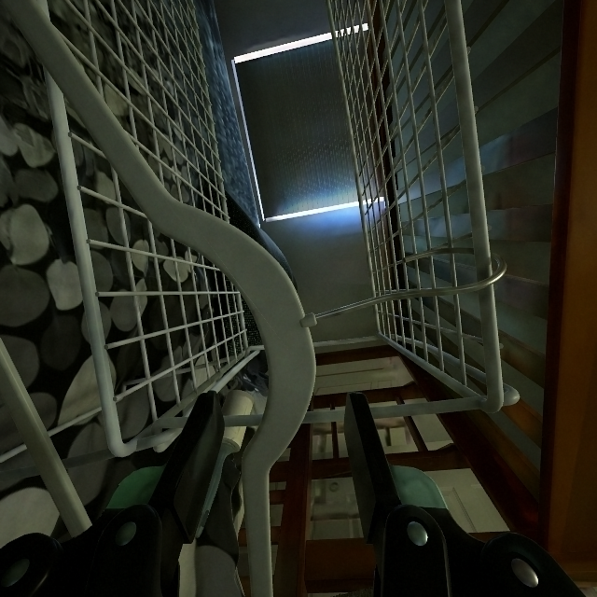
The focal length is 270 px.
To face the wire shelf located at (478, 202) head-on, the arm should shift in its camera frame up.
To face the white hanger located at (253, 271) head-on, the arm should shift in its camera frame up.
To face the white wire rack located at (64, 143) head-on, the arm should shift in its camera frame up.
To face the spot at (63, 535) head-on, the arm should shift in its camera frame down.
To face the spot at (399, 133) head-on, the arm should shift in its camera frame up.
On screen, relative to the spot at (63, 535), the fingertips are higher.
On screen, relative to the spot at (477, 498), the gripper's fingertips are higher.
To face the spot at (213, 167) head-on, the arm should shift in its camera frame up.
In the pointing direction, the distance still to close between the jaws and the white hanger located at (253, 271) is 2.8 centimetres.
